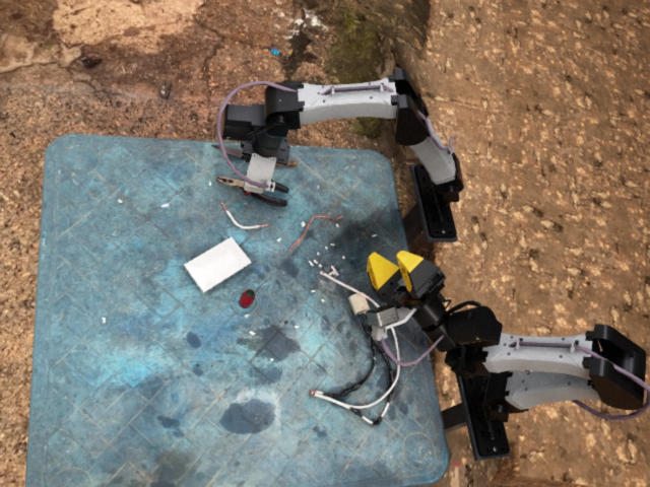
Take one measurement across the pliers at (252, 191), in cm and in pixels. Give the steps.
Physical size ≈ 16.0 cm
Edges: (219, 176), (285, 206)
Apparent size = √((285 - 219)² + (206 - 176)²) = 72 px
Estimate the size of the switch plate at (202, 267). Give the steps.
Physical size ≈ 12.2 cm
Edges: (192, 279), (240, 249)
Apparent size = √((240 - 192)² + (279 - 249)²) = 57 px
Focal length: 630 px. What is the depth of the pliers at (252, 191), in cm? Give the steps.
Distance from the camera = focal length · physical size / apparent size = 630 · 16.0 / 72 = 140.0 cm
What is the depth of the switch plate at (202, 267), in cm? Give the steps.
Distance from the camera = focal length · physical size / apparent size = 630 · 12.2 / 57 = 134.8 cm
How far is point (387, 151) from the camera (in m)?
2.529
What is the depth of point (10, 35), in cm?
230.3
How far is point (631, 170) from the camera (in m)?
2.465
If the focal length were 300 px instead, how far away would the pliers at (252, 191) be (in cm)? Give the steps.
Distance from the camera = focal length · physical size / apparent size = 300 · 16.0 / 72 = 66.7 cm
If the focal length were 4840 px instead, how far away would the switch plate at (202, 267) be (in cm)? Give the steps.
Distance from the camera = focal length · physical size / apparent size = 4840 · 12.2 / 57 = 1035.9 cm
